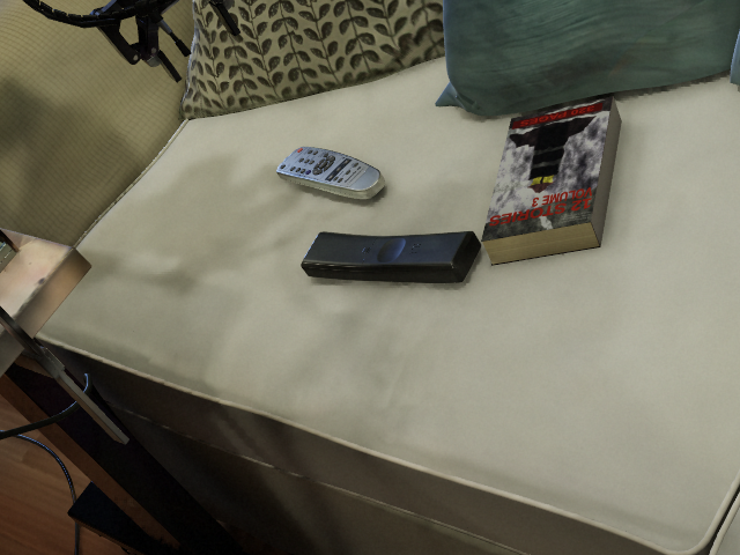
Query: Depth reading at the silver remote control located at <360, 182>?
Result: 1.46 metres.
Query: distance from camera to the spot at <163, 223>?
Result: 1.62 metres.
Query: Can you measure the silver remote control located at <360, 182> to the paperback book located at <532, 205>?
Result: 0.24 metres.
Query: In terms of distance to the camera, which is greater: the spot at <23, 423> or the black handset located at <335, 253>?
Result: The spot at <23, 423>.
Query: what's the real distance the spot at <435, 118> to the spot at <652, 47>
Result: 0.27 metres.
